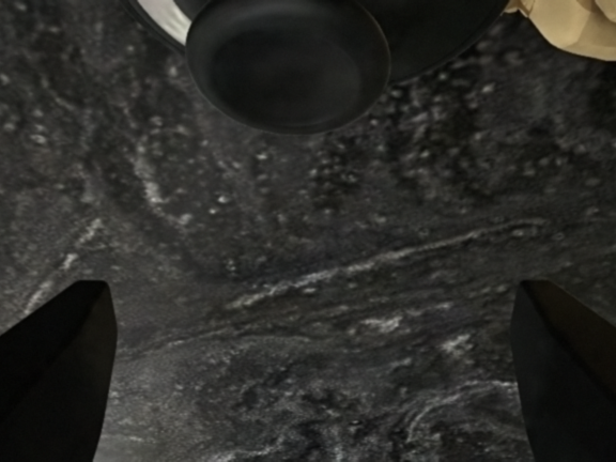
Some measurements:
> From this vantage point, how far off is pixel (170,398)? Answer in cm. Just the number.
34.6
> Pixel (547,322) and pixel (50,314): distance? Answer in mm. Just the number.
57
